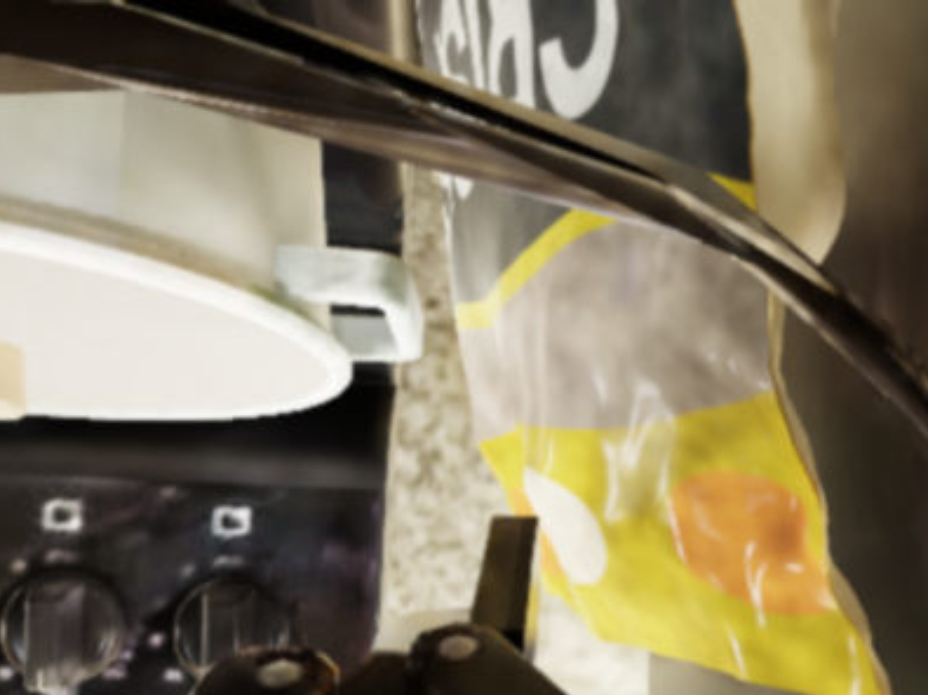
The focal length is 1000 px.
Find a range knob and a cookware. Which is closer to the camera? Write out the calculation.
Range knob: pixel (88, 621), depth ≈ 45.0 cm
Cookware: pixel (104, 343), depth ≈ 31.8 cm
Compare the depths: 31.8 < 45.0
Closer: cookware
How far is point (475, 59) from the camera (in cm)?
19.6
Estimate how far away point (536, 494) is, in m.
0.17
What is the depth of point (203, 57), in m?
0.04
